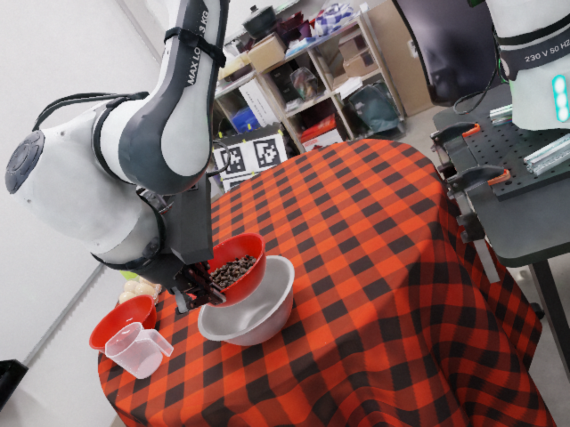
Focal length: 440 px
(1) Less than 200 centimeters between the lens and the clear measuring jug at (x=134, y=358)? (yes/no)
Solution: yes
(2) Less than 55 centimeters between the lens and the surface at (x=145, y=304)? (yes/no)
Solution: no
(3) Less than 300 centimeters between the lens and the surface at (x=483, y=49)? (yes/no)
Solution: yes
(4) Less than 19 centimeters between the lens and the surface at (x=130, y=139)? (yes/no)
Solution: no
(5) Less than 50 centimeters between the lens and the surface at (x=293, y=211)? (yes/no)
Solution: no
(6) Less than 95 centimeters between the lens and the surface at (x=512, y=221)? (yes/no)
Solution: yes
(7) is the surface at (x=568, y=312) more distant from the lens than the surface at (x=526, y=302)
(yes/no)
Solution: yes
(8) Please compute the straight-line distance between the surface at (x=512, y=221) and the clear measuring jug at (x=134, y=358). [centimeters]
Solution: 70.4 centimeters
